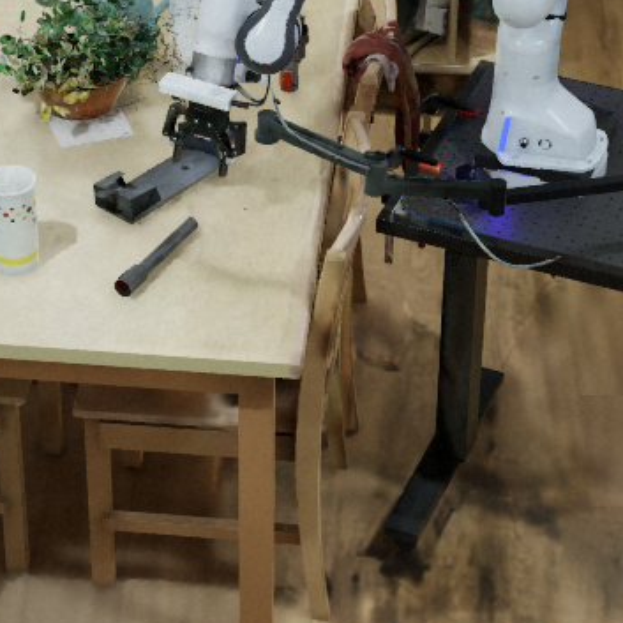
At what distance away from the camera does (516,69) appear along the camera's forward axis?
13.959ft

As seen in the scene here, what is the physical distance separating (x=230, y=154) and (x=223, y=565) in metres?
0.892

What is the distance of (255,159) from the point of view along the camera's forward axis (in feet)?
14.789

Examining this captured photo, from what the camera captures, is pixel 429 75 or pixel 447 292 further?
pixel 429 75

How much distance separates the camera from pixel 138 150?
4526 millimetres

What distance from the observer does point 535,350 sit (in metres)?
5.258

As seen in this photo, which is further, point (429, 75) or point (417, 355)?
point (429, 75)

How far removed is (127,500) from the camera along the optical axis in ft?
15.933

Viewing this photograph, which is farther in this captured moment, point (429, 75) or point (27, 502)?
point (429, 75)

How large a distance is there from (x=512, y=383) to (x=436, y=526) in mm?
481

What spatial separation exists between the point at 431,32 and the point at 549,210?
1.880 metres

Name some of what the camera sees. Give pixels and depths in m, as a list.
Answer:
- white container [13,207]: 4.121 m
- dark grey tube [138,272]: 4.170 m
- white paper sheet [71,138]: 4.554 m
- potted green plant [53,66]: 4.501 m

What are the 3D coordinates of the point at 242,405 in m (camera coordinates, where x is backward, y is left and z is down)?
(-4.129, 0.116, 0.157)

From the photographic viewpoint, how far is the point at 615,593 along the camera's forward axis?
15.317 feet

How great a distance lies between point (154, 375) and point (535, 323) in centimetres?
143.4

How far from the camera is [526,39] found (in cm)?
422.8

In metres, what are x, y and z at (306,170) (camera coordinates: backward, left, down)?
(-4.482, 0.010, -0.259)

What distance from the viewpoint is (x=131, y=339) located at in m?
4.074
